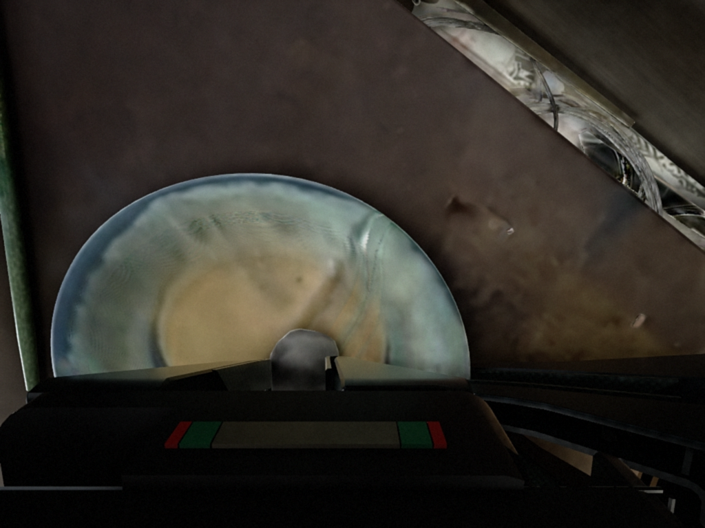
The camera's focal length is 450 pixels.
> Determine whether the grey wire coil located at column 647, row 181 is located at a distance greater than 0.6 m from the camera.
nope
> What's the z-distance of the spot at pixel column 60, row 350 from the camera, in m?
~0.131 m
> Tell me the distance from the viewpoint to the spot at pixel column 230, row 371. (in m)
~0.096 m
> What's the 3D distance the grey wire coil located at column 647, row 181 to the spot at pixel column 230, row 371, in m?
~0.257 m
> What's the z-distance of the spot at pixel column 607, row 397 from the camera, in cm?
~10.3 cm
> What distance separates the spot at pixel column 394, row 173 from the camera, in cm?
~13.5 cm
